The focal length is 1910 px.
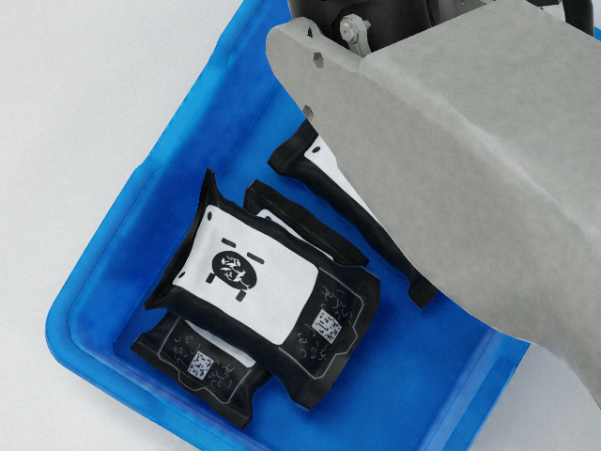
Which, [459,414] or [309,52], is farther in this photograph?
[459,414]

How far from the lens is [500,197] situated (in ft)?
2.426

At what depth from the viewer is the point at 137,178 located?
1.076 metres

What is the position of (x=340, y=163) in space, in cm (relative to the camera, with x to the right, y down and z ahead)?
(1.7, -2.6, 81.7)

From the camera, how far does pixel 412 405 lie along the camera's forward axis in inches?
43.87

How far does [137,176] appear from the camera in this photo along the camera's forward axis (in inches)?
42.40

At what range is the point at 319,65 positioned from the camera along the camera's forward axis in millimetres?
804

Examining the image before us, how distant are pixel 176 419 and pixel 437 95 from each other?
0.357 m

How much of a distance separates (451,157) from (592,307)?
83 millimetres

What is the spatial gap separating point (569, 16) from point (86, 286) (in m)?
0.303

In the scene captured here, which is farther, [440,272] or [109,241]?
[109,241]

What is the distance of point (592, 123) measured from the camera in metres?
0.751

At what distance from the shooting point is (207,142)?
1.121 meters

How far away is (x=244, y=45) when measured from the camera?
1.107 metres

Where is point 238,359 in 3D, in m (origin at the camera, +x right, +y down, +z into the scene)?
(-0.036, 0.077, 1.094)

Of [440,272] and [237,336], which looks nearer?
[440,272]

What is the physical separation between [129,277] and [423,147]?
0.381m
